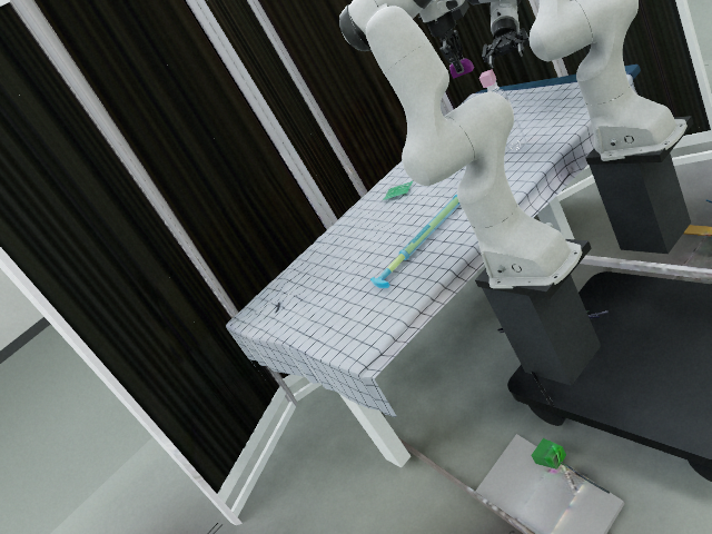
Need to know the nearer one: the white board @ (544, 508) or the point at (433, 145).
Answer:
the point at (433, 145)
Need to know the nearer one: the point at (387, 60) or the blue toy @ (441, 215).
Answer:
the point at (387, 60)
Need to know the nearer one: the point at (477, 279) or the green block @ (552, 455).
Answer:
the point at (477, 279)
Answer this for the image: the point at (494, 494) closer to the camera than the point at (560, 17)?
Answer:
no
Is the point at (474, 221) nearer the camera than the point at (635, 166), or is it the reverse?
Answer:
the point at (474, 221)
